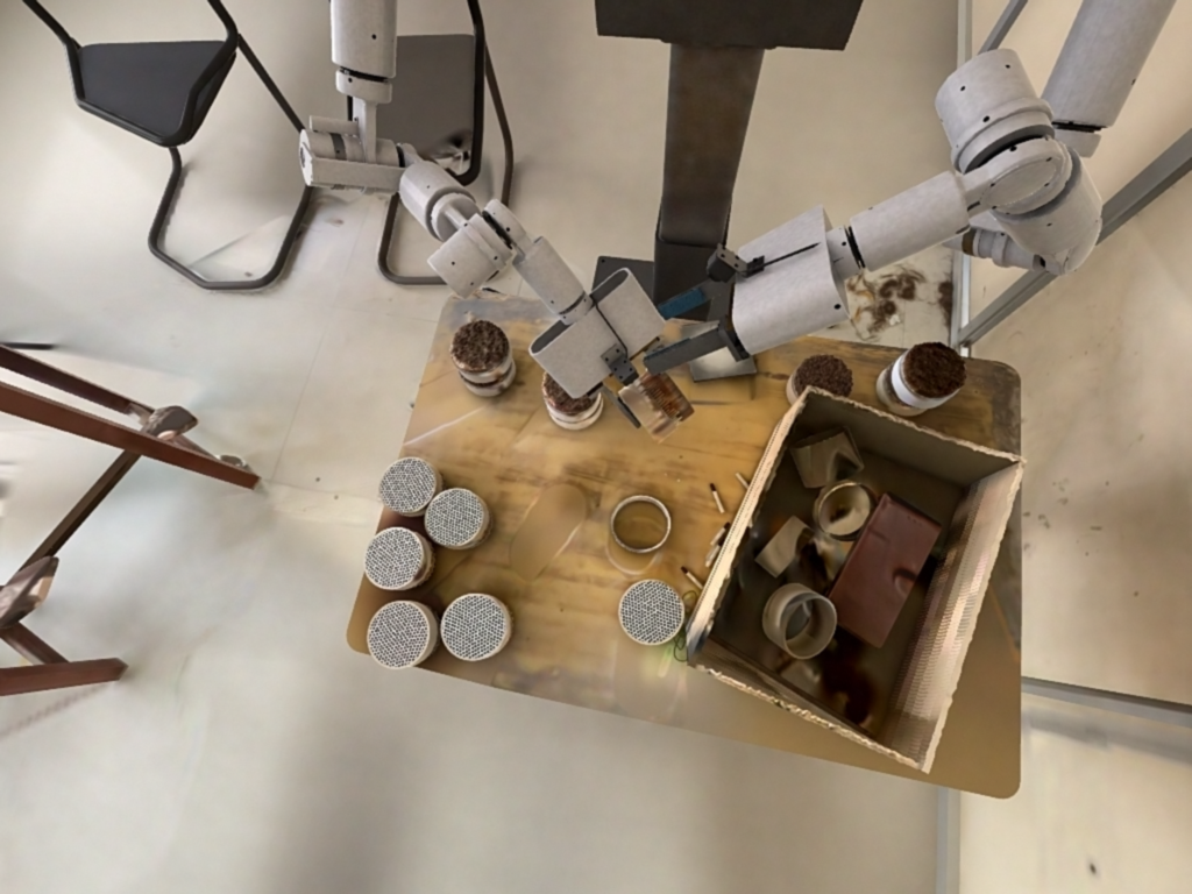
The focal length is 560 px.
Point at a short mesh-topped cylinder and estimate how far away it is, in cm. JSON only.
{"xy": [469, 518], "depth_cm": 90.0}
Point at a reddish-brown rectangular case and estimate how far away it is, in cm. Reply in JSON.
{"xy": [891, 547], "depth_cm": 78.8}
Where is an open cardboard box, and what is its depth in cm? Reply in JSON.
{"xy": [962, 565], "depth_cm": 77.2}
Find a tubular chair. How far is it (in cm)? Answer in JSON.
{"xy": [189, 103], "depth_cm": 177.8}
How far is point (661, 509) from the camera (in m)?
0.95
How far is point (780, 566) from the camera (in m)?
0.78
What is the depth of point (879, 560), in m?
0.79
